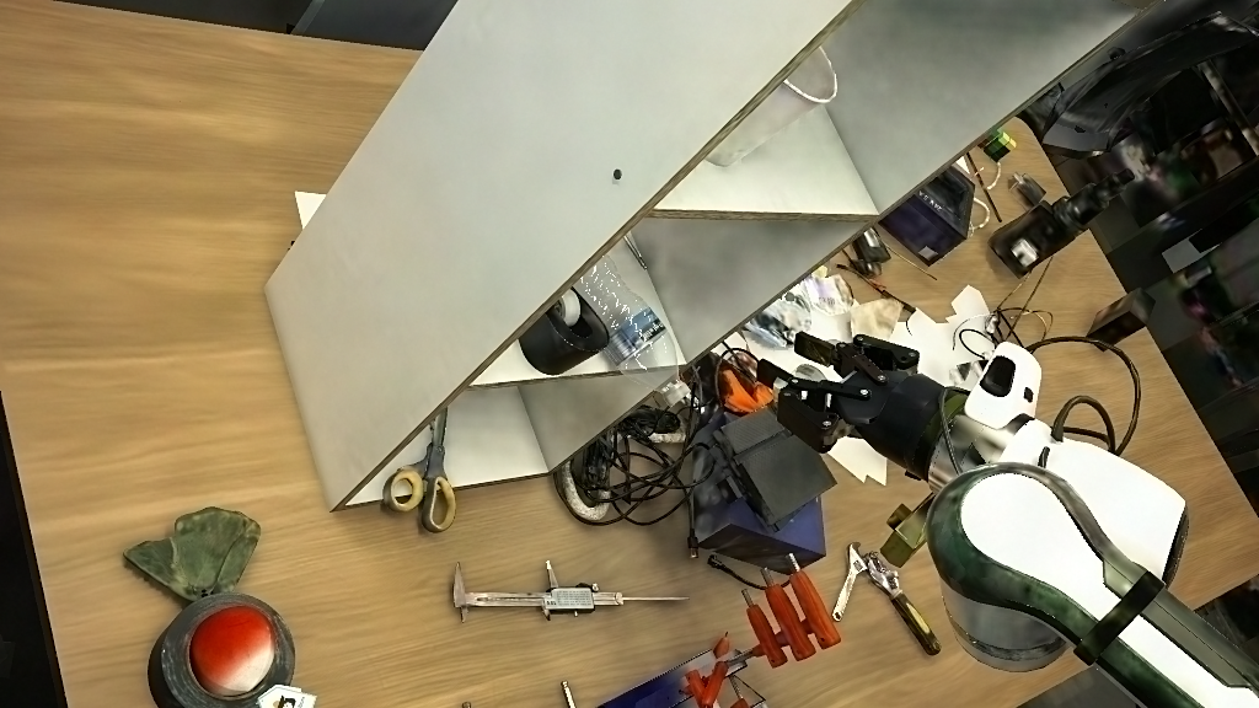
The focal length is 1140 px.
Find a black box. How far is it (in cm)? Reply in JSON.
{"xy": [792, 464], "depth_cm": 158.4}
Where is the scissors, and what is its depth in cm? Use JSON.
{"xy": [433, 467], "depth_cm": 135.3}
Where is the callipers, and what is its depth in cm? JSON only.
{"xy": [583, 591], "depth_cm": 140.9}
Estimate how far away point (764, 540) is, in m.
1.55
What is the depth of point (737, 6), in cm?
77.5
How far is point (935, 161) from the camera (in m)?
1.01
